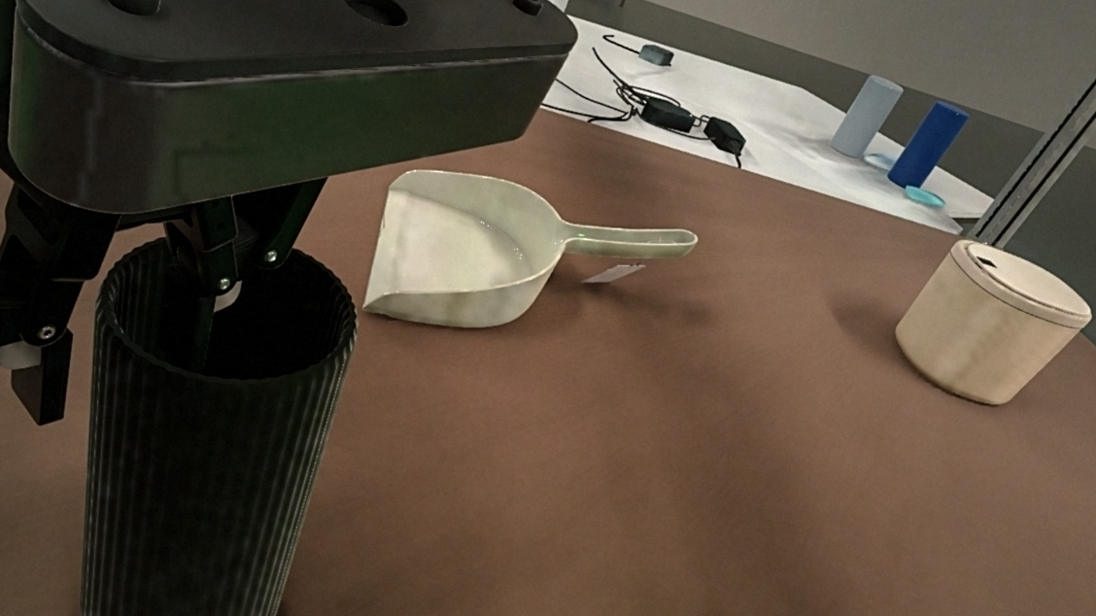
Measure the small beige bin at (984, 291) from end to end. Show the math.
Physical span ≈ 17.3 cm
Endpoints: (946, 389), (1034, 265)
Span in pixels = √((1034 − 946)² + (389 − 265)²) = 152 px
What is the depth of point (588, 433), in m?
0.593
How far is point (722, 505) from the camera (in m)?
0.573
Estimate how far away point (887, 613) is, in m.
0.535
